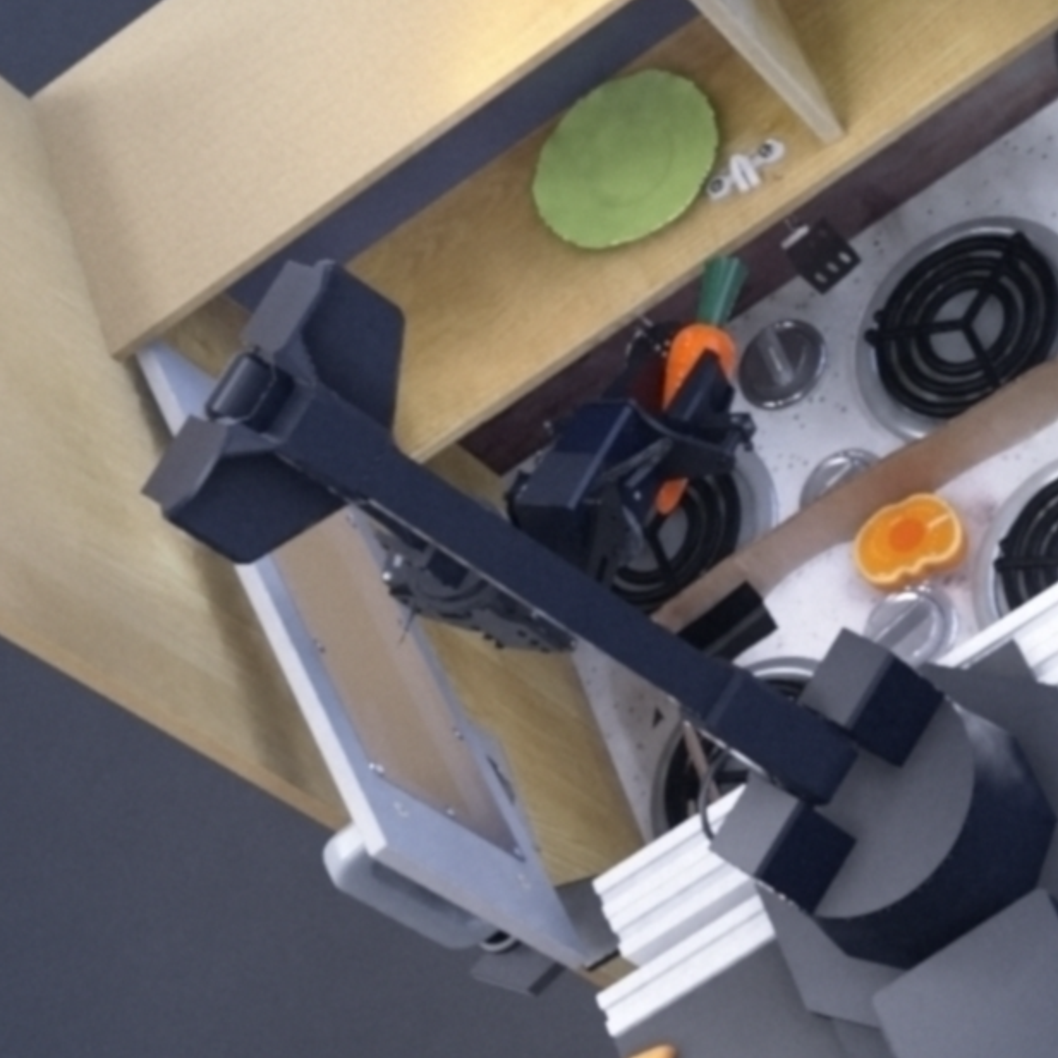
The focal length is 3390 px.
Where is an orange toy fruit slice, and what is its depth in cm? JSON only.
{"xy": [885, 565], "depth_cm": 174.7}
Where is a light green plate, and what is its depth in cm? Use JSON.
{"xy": [626, 136], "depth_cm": 165.2}
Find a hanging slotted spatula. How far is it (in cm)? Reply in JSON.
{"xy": [801, 251], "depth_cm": 179.6}
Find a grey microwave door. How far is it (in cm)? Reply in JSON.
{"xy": [399, 842], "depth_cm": 134.8}
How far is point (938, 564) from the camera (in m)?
1.734
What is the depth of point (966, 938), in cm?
131.1
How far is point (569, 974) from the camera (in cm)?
252.3
